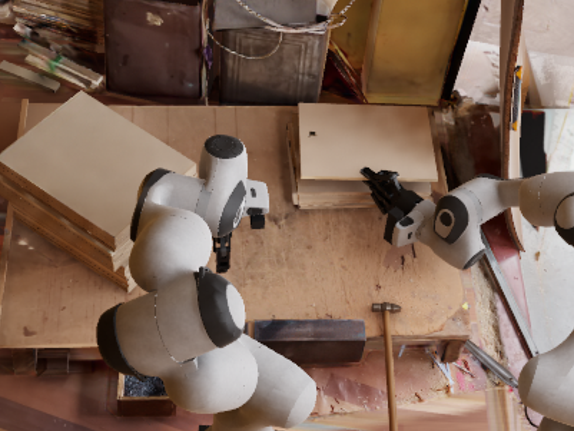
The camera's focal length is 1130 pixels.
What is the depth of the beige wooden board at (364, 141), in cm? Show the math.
Actual span ≈ 31.7 cm
Opposite edges: (299, 141), (432, 143)
Apparent span = √((432 - 299)² + (143 - 141)²) = 133 px
Distance from the camera = focal length · actual span / apparent span = 1130 · 31.7 / 133 = 269.3 cm
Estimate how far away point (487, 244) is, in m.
2.786
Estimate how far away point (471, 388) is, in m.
2.542
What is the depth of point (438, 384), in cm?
253.4
